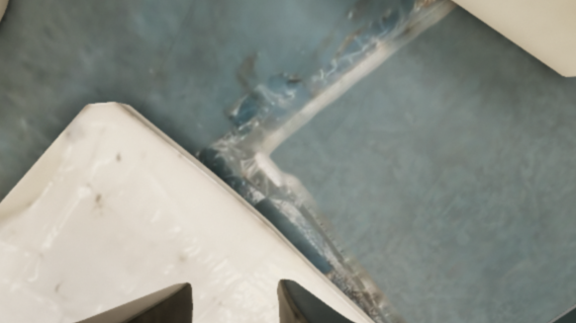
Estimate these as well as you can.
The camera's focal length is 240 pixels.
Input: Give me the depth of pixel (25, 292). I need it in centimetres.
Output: Roughly 10.9 cm from the viewpoint.
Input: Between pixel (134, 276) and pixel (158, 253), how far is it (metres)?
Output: I'd say 0.020 m.
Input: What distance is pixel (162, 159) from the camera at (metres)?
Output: 0.117 m.
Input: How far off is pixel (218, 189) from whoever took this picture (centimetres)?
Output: Around 12.5 cm.
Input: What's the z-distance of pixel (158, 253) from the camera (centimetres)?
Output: 12.3 cm.
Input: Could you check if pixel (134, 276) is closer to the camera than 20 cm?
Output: Yes.
